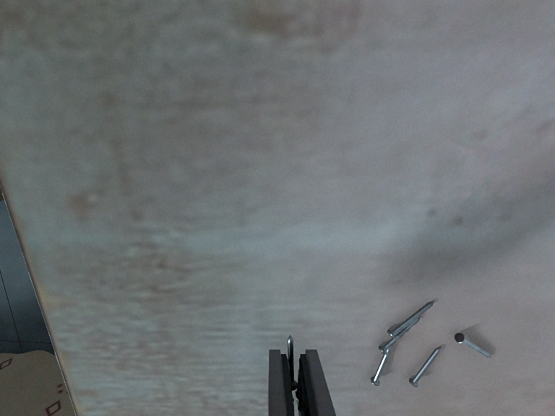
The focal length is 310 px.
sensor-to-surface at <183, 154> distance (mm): 103
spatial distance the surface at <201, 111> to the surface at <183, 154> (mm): 16
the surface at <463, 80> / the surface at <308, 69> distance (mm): 50
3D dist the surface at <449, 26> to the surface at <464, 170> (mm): 47
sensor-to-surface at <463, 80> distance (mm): 102
